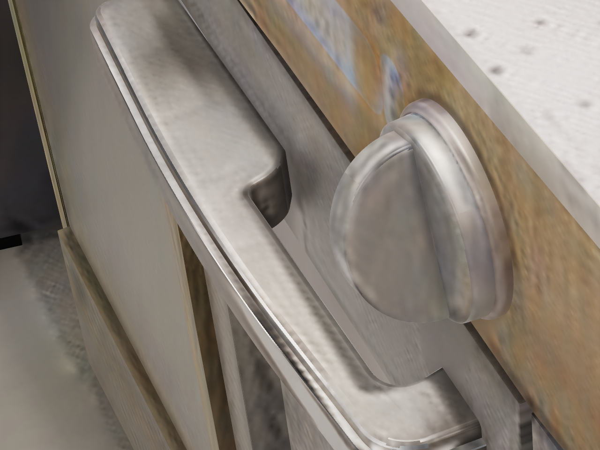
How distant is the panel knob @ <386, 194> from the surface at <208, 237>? 140 mm
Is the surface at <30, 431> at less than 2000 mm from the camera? Yes
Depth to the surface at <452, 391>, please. 550 mm
